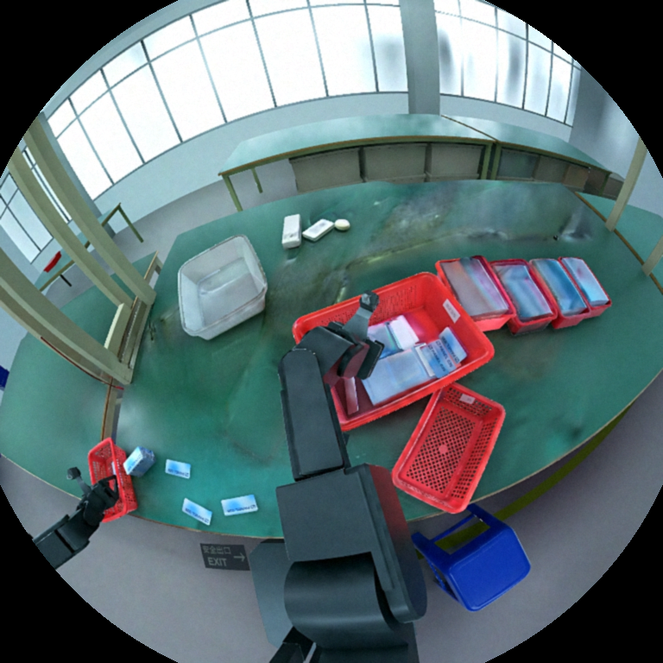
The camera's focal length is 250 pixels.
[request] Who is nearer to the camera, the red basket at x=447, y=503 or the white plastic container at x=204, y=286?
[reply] red basket
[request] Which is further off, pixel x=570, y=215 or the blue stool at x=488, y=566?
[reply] pixel x=570, y=215
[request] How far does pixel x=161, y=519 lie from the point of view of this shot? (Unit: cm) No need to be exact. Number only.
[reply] 39
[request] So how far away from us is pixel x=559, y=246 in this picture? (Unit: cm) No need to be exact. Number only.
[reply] 66
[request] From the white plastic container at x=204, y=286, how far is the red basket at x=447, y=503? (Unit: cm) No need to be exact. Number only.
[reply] 91
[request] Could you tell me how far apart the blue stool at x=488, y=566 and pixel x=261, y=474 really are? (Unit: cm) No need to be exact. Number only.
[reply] 77
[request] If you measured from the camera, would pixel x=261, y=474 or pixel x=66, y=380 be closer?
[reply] pixel x=261, y=474
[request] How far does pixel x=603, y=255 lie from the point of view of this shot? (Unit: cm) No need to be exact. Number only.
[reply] 61
